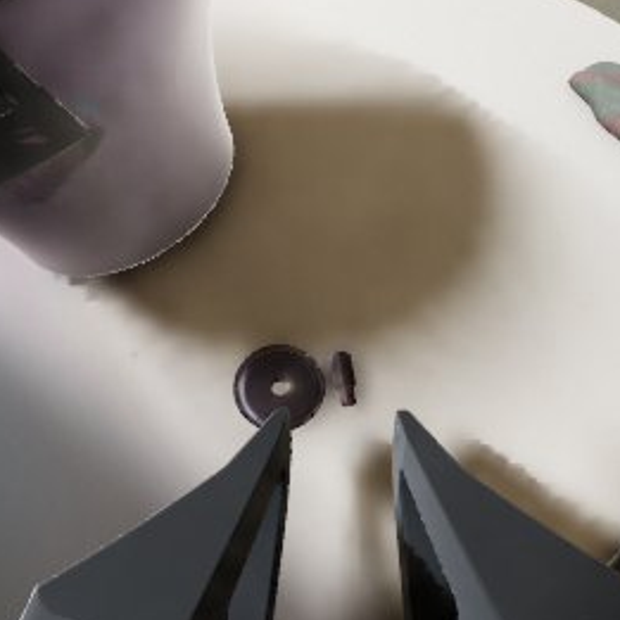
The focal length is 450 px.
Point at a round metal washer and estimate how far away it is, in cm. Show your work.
Location: (245, 395)
Edge pixels: (232, 387), (325, 387)
Size in pixels = 325 - 232 = 93 px
True size ≈ 3.1 cm
Distance = focal length * true size / size in pixels = 450 * 3.1 / 93 = 15.0 cm
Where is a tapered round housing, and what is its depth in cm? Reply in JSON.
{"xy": [72, 79], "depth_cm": 7.8}
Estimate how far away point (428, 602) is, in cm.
7.0
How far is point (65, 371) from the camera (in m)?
0.145
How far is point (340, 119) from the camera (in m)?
0.220
